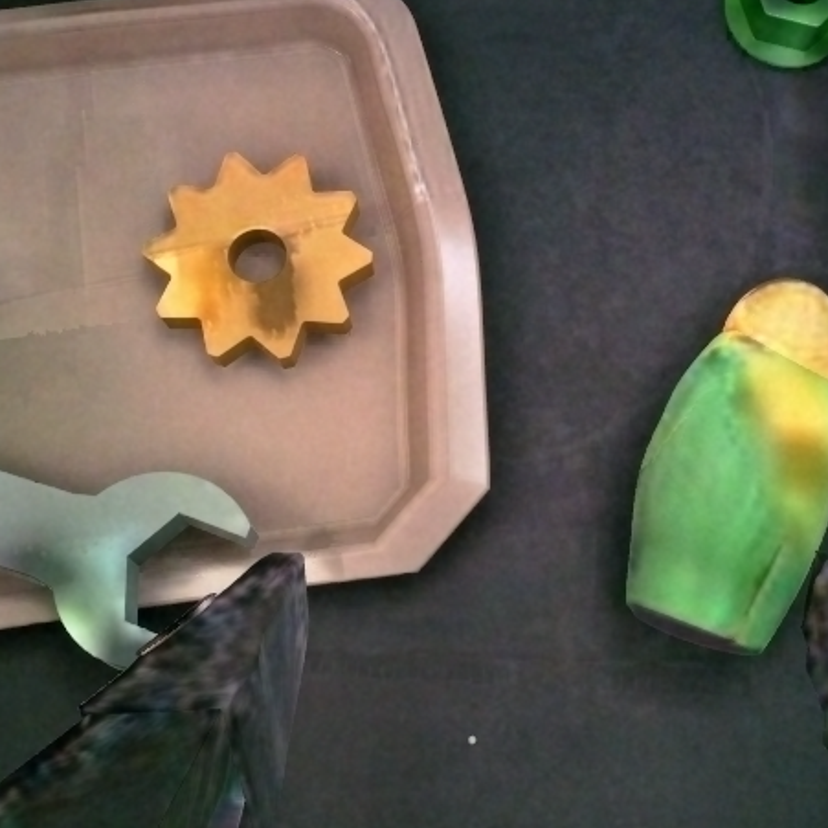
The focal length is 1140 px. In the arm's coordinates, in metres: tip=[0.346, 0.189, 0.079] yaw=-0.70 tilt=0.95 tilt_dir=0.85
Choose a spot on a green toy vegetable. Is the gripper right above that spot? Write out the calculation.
Green toy vegetable: pixel (711, 465)
Where the gripper would land: (501, 629)
Offset right in the image ≈ 0.042 m
Offset up in the image ≈ 0.032 m
Image right, in the arm's axes = (cos(yaw), sin(yaw)) = (cos(-0.70), sin(-0.70)) = (0.765, -0.644)
Image up, in the arm's axes = (-sin(yaw), cos(yaw)) = (0.644, 0.765)
Move = offset right · image right + offset up · image up = 0.042 · (0.765, -0.644) + 0.032 · (0.644, 0.765) = (0.053, -0.003) m
Goal = tip + move = (0.346, 0.189) + (0.053, -0.003) = (0.399, 0.186) m
Distance to move = √(0.053² + (-0.003)²) = 0.053 m
Lined up (within 0.02 m)? 0.053 ≥ 0.02, so no
